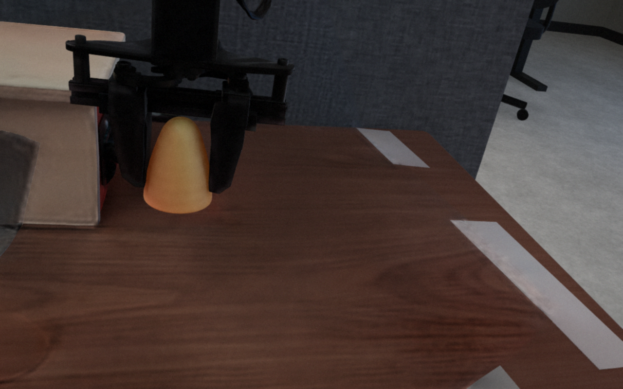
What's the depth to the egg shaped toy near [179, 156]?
The egg shaped toy near [179, 156] lies at roughly 260 mm from the camera.

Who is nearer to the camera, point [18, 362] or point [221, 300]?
Comparing how far point [18, 362] and point [221, 300] are from the camera, the nearer is point [18, 362].

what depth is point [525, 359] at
The range from the camera to point [525, 359] is 318 mm.

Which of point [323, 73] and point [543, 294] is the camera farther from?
Of the two, point [323, 73] and point [543, 294], the farther is point [323, 73].

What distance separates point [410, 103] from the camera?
The distance from the camera to point [410, 103] is 613 mm.

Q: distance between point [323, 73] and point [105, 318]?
Point [323, 73] and point [105, 318] sit about 360 mm from each other.

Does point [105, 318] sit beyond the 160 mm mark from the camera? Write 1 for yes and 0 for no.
1

